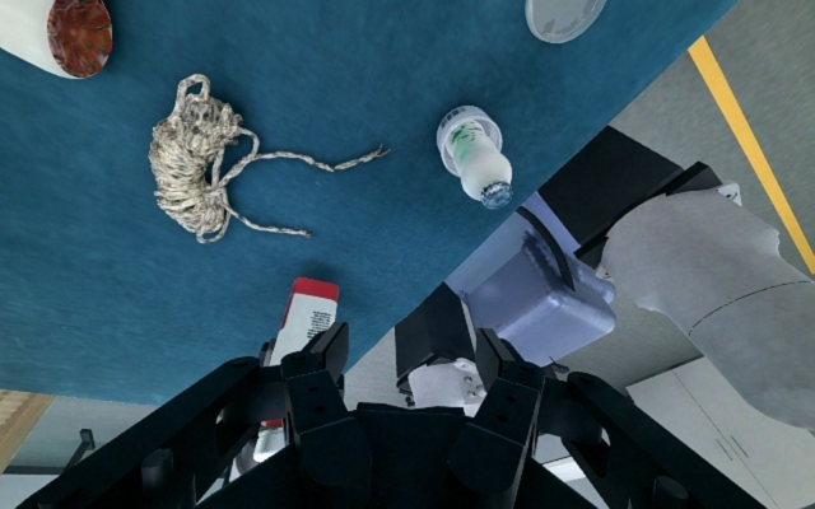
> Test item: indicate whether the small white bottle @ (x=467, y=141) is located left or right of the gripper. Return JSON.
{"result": "right"}
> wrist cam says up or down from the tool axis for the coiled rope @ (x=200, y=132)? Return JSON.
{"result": "up"}
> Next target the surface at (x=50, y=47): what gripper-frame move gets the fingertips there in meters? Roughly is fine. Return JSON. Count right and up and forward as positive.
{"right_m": -0.23, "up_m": 0.17, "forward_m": 0.04}
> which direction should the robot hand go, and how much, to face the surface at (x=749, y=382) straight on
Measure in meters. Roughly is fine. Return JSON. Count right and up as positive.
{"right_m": 0.30, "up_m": -0.08}
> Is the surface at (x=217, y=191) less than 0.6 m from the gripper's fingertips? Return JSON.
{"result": true}
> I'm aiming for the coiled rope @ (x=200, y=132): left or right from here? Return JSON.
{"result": "left"}
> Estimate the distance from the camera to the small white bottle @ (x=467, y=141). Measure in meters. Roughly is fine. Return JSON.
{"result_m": 0.23}
